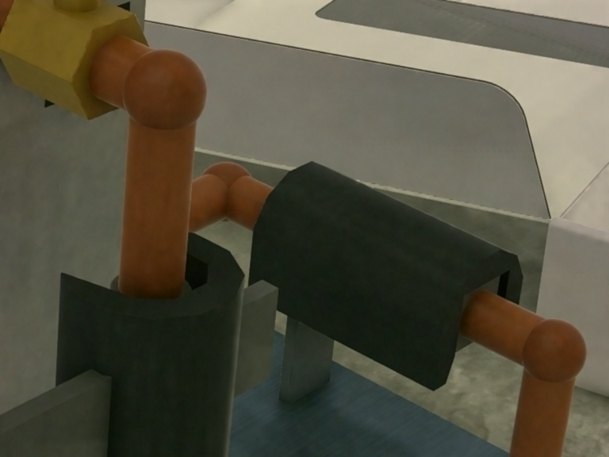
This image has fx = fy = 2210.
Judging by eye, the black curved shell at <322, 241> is 69 centimeters from the camera.
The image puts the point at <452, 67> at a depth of 89 centimeters.
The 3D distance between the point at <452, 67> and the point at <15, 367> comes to 34 centimeters.
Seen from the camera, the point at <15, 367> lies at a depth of 60 centimeters.
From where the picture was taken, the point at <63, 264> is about 60 centimeters away.
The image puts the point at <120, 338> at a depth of 52 centimeters.
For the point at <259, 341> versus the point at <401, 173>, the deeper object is the point at <401, 173>.
